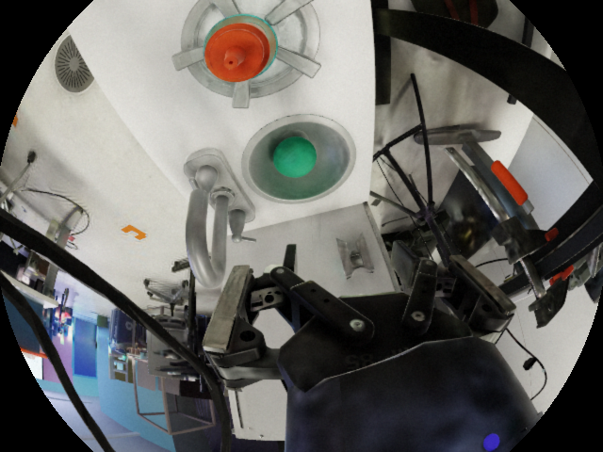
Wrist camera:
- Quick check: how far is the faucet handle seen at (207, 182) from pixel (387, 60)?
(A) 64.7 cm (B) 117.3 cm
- A
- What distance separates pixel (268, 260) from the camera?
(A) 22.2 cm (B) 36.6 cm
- B
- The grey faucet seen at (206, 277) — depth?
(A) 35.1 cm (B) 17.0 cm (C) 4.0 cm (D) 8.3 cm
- B
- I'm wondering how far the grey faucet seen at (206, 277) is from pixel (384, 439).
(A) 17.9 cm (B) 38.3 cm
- A
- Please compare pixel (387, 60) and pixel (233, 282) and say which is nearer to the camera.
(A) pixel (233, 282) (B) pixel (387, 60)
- A
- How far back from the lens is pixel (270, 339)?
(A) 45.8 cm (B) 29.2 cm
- B
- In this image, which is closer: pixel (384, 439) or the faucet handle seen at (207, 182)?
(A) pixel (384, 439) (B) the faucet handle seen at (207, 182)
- A
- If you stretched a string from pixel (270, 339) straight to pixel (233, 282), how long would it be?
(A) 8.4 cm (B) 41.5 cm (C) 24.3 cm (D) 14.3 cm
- C
